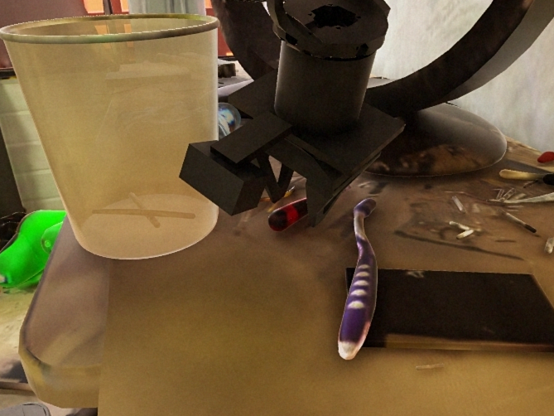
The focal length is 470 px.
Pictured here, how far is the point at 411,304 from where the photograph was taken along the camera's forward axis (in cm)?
29.2

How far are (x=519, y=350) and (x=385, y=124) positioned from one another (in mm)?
156

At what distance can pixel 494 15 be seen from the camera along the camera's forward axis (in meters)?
0.41

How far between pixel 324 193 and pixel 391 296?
0.08 meters

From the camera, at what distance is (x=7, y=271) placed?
1.52 meters

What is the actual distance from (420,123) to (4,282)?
1.49 metres

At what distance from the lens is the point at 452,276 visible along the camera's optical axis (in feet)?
1.04

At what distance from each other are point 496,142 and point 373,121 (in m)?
0.26

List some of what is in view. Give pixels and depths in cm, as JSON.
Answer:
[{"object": "translucent beige tub", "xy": [128, 122], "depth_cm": 29.4}, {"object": "black rectangular slab", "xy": [486, 318], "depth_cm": 27.9}]

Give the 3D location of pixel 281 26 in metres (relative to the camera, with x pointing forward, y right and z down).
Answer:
(0.247, 0.003, -0.096)

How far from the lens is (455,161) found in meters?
0.46

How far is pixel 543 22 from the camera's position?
42.8cm

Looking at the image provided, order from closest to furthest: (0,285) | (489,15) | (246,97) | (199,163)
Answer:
(199,163) < (246,97) < (489,15) < (0,285)

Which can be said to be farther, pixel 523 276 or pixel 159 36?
pixel 523 276

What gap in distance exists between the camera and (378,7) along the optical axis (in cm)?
27.7

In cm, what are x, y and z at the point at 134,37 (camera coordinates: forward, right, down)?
(26.9, -8.2, -9.8)

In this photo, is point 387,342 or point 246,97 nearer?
point 387,342

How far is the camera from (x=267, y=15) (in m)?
0.73
